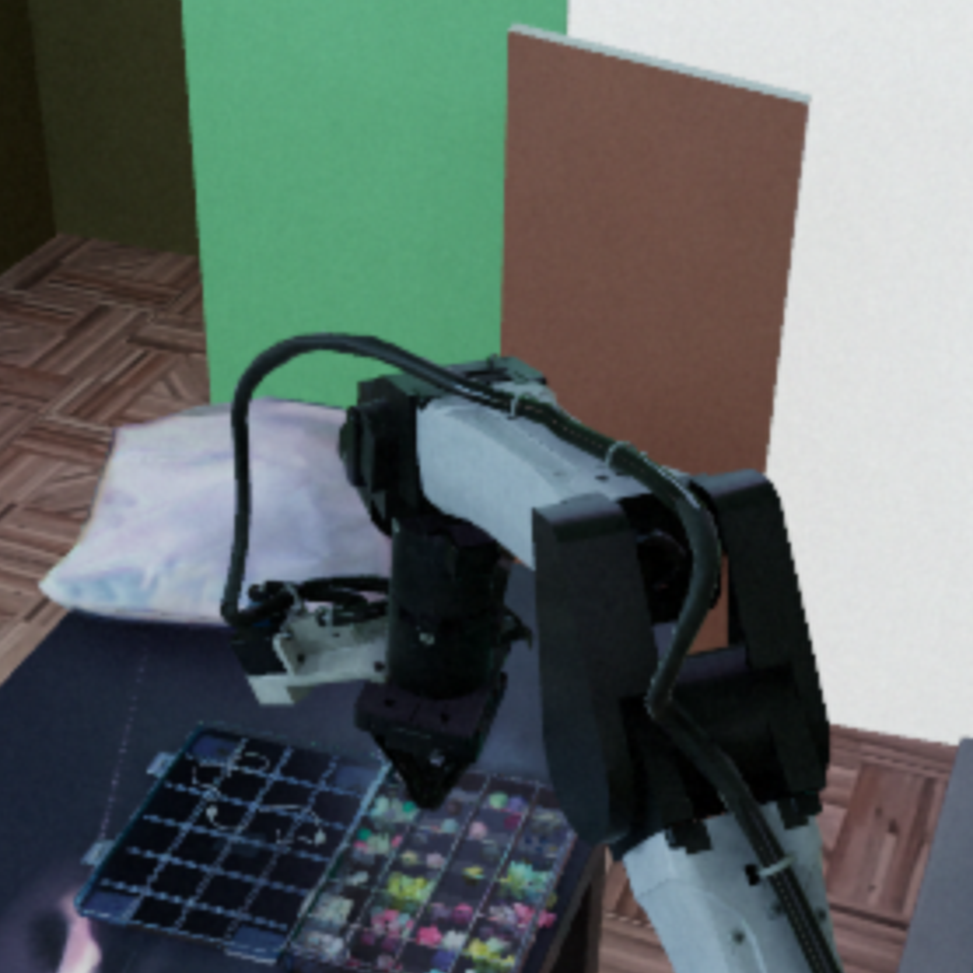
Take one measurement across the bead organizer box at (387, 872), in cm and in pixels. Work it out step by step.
Actual size ≈ 26.1 cm
Endpoints: (136, 810), (556, 915)
Size in the image = √((556 - 136)² + (915 - 810)²) = 433 px
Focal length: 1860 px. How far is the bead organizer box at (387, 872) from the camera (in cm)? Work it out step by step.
Distance = focal length × actual size / size in the image = 1860 × 26.1 / 433 = 112.1 cm
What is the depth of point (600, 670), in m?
0.665
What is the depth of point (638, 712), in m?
0.671
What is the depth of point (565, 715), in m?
0.691
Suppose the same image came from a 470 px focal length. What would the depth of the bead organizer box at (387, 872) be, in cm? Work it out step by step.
Distance = focal length × actual size / size in the image = 470 × 26.1 / 433 = 28.3 cm
